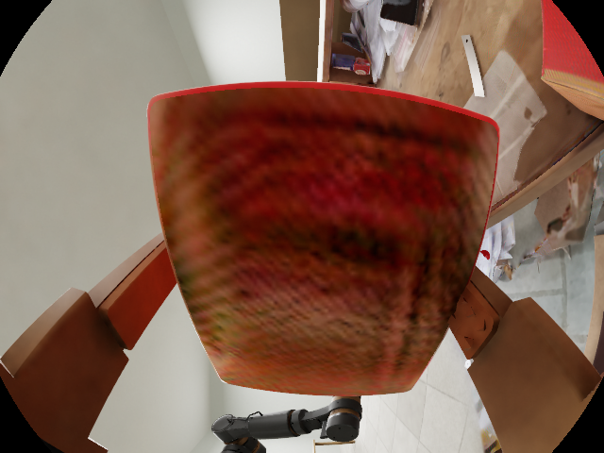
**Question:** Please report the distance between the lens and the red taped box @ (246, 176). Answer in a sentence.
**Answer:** The z-distance from the camera to the red taped box @ (246, 176) is 0.036m.

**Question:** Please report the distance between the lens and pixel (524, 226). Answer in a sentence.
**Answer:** The z-distance from the camera to pixel (524, 226) is 0.692m.

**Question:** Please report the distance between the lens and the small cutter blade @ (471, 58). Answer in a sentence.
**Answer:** The z-distance from the camera to the small cutter blade @ (471, 58) is 0.170m.

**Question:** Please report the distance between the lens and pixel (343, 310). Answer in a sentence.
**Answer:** The z-distance from the camera to pixel (343, 310) is 0.044m.

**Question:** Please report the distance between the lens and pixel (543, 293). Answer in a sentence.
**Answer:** The z-distance from the camera to pixel (543, 293) is 0.544m.

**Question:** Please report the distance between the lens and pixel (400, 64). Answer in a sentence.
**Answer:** The z-distance from the camera to pixel (400, 64) is 0.348m.

